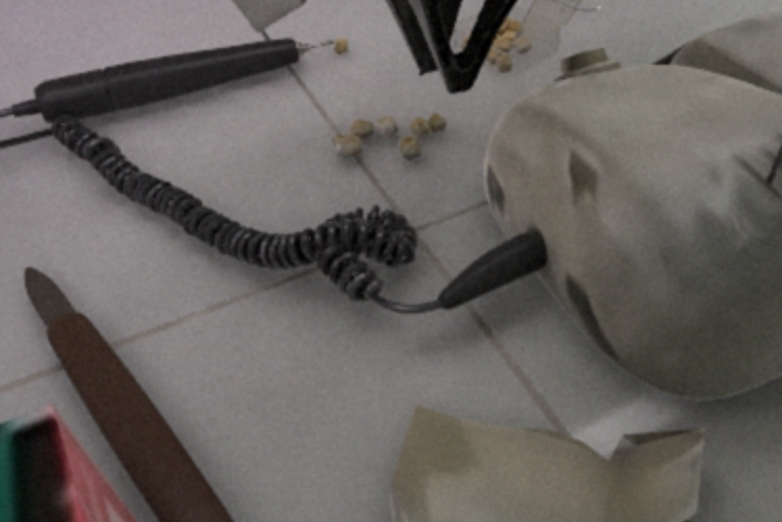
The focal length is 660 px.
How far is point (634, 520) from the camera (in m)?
0.197
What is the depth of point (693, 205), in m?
0.212
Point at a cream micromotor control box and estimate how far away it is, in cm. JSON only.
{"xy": [622, 195], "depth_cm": 22.8}
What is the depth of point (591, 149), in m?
0.241
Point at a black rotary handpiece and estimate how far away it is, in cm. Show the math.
Location: (53, 105)
Opposite edges: (12, 110), (333, 43)
Apparent span = √((333 − 12)² + (110 − 43)²) = 328 px
Actual span ≈ 19.1 cm
Distance from the camera = focal length × actual span / apparent span = 660 × 19.1 / 328 = 38.4 cm
